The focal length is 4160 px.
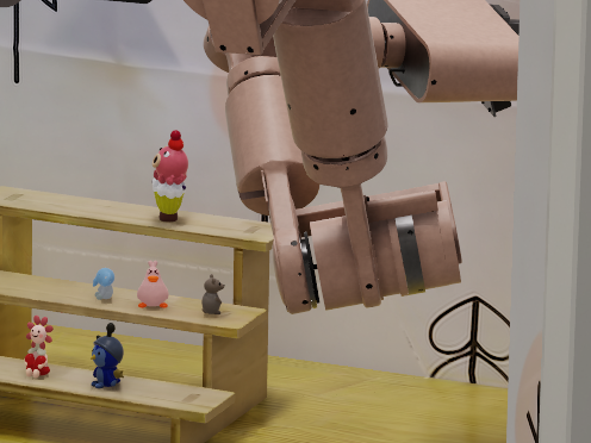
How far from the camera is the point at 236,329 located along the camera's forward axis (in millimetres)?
3613

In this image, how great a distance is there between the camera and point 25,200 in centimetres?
376.7

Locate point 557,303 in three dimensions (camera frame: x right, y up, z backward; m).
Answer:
(0.193, -0.060, -3.067)

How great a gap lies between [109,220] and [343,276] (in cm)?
55.6

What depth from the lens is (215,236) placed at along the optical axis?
12.045 feet

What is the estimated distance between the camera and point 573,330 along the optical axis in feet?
10.074

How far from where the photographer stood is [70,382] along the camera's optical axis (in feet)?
11.945

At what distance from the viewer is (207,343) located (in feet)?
11.909

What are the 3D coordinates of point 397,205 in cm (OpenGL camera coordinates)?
(7.8, 1.2, -319.5)

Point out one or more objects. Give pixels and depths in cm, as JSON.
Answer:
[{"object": "blue figurine", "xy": [112, 348], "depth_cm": 361.4}]

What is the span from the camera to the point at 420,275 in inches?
125.90

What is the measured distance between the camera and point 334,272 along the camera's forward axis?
10.474 ft

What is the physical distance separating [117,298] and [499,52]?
18.16 inches
